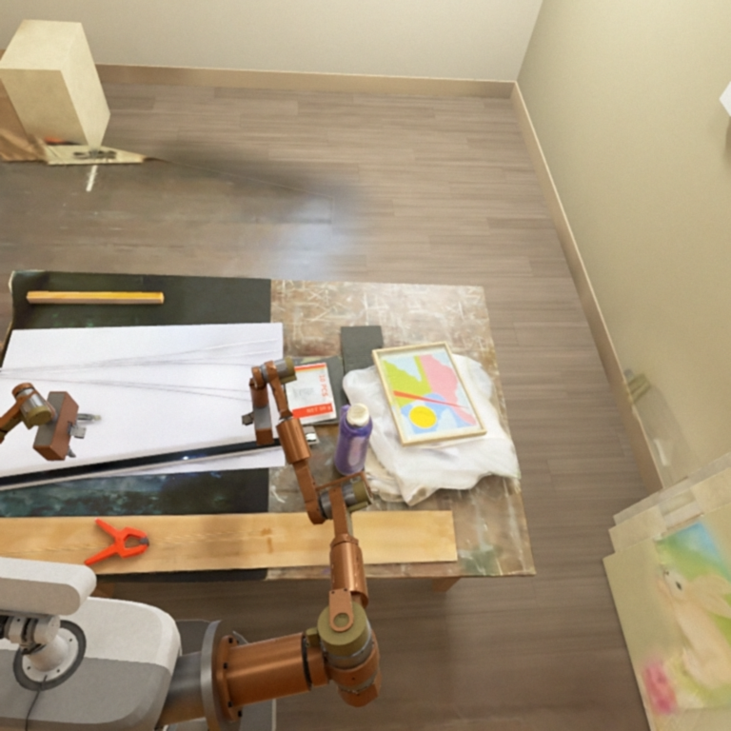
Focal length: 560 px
Prompt: How far from the camera would you say the orange spring clamp at 113,551 is? Tell me briefly.
Response: Somewhere near 1.42 metres.

Prompt: Of the point at 227,709 and the wooden batten at 54,296, which lies nearer to the camera? Answer in a sentence.
Response: The point at 227,709 is the nearer one.

Prompt: At what distance from the camera does the point at 218,365 appear? Answer in a sentence.
Response: That's 1.77 metres.

Prompt: What's the 3D distance the long straightedge ruler at 37,473 to the dark grey book at 335,383? Tell me briefly.
Response: About 0.86 metres.

Prompt: Tell me: the point at 208,282 or the long straightedge ruler at 37,473, which is nearer the camera? Reply in plain English.
Response: The long straightedge ruler at 37,473, by the look of it.

Prompt: Estimate the real-world distance between the orange spring clamp at 113,551 and the wooden batten at 54,296. Tell me briefly.
Response: 0.88 metres

Prompt: What's the distance from my viewpoint to the dark grey book at 335,383? Tell me briefly.
Response: About 1.76 metres from the camera.

Prompt: What depth does the camera see the black table mat at 217,295 at? Answer in a sentence.
Response: It's 1.92 metres away.

